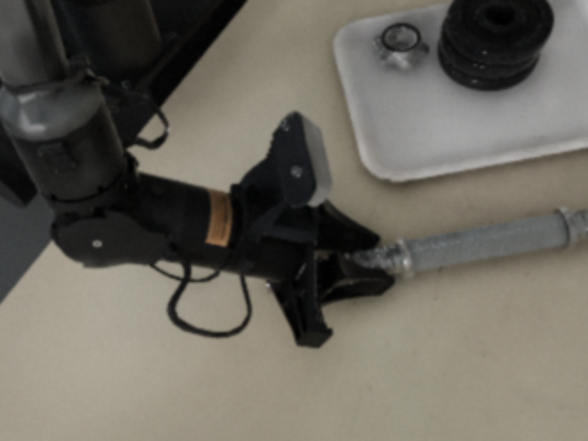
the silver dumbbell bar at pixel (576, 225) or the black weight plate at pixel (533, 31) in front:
The silver dumbbell bar
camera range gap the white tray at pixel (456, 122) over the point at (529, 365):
11.8 centimetres
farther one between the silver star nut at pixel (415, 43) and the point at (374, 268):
The silver star nut at pixel (415, 43)
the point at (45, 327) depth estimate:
57.0 centimetres
